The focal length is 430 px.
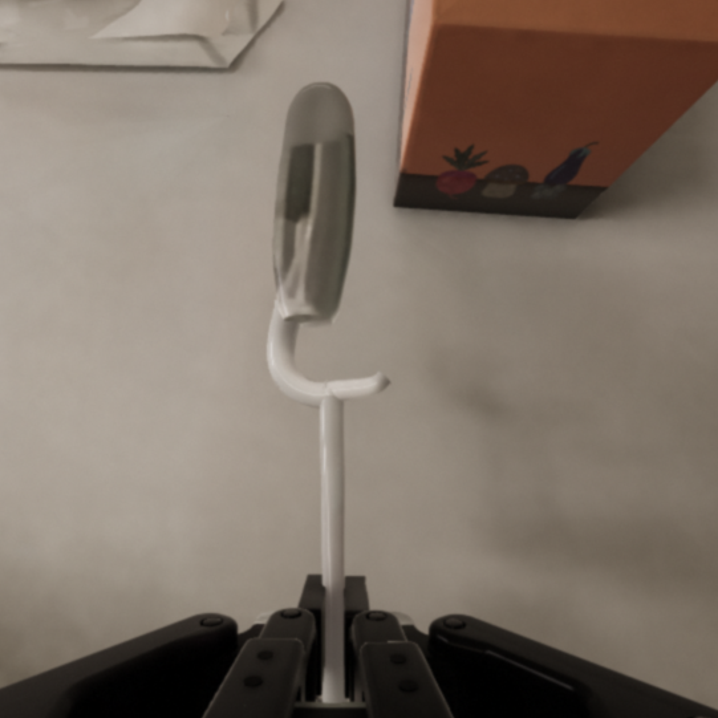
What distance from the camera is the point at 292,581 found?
0.778ft

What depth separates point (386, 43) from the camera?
31.1 centimetres

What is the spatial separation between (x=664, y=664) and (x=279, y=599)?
0.225m

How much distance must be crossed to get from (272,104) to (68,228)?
0.154 meters

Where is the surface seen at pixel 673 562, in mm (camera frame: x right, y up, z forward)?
(184, -121, 248)

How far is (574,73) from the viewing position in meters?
0.187

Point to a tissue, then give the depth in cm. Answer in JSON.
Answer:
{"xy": [72, 15], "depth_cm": 30.1}

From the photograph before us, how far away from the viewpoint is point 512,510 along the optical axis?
251 millimetres

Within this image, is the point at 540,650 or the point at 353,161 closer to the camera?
the point at 540,650

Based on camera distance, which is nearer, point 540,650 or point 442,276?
point 540,650

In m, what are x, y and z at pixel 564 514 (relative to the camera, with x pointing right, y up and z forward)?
(0.121, -0.094, 0.251)

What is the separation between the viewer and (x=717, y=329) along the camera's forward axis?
278 millimetres

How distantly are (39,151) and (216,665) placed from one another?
332mm

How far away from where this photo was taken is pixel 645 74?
18.6 centimetres

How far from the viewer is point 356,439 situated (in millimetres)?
256

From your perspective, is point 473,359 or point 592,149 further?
point 473,359

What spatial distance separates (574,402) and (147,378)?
26.0 centimetres

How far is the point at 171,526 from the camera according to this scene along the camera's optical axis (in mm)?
241
